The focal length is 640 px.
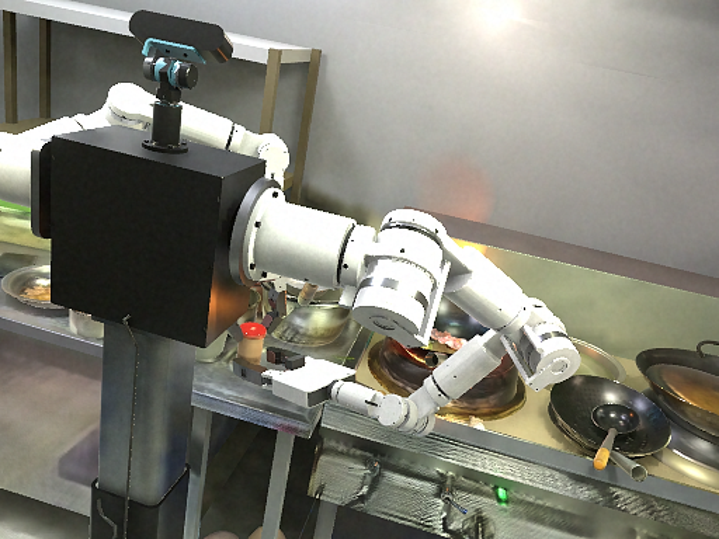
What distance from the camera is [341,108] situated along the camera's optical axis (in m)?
2.33

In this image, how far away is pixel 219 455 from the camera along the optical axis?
8.212ft

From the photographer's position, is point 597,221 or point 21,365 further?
point 597,221

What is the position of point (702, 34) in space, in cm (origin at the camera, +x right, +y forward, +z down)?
(108.3, 201.1, -74.2)

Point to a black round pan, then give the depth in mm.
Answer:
(573, 404), 1741 mm

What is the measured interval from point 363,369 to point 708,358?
1048 mm

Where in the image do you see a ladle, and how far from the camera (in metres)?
(615, 420), 1.719 metres

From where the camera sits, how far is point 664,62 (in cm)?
205.8

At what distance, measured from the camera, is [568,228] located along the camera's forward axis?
2.29m

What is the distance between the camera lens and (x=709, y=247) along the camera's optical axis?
87.02 inches

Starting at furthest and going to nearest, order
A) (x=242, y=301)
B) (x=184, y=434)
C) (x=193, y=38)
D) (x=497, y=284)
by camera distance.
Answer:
(x=184, y=434) > (x=242, y=301) > (x=497, y=284) > (x=193, y=38)

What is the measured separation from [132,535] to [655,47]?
2025mm

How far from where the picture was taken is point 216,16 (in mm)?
2314

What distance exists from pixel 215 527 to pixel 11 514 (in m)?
0.69

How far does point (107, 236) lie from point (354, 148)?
4.844ft

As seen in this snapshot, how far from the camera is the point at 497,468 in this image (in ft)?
4.96

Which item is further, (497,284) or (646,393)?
(646,393)

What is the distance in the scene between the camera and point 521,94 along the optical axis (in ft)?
7.15

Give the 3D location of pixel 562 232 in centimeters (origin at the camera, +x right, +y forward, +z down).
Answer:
(73.2, 230.0, -13.4)
